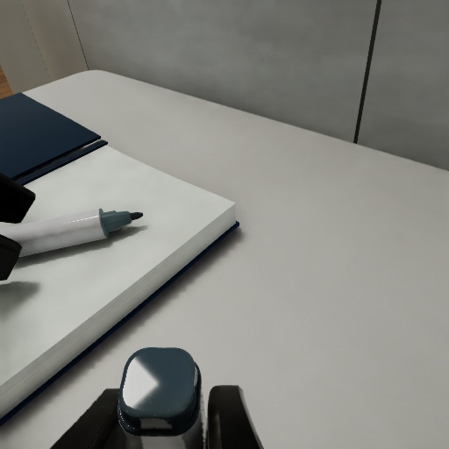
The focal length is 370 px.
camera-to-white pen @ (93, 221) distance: 7.7 inches
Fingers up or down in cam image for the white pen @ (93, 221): up
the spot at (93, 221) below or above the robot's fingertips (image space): above
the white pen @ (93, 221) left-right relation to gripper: left
